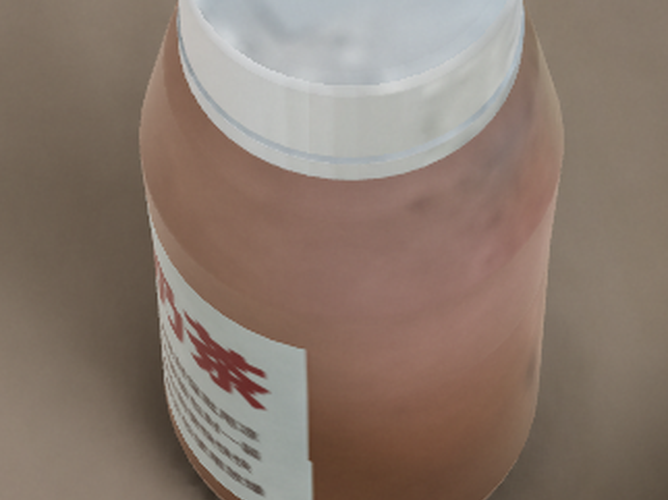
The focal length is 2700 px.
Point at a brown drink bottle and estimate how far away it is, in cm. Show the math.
Location: (291, 407)
Edge pixels: (156, 275), (547, 275)
Size in pixels = 547 - 156 = 391 px
Physical size ~ 5.0 cm
Depth = focal length * physical size / size in pixels = 2700 * 5.0 / 391 = 34.5 cm
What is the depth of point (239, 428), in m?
0.360
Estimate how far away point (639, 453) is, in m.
0.394
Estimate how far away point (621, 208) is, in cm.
41.8
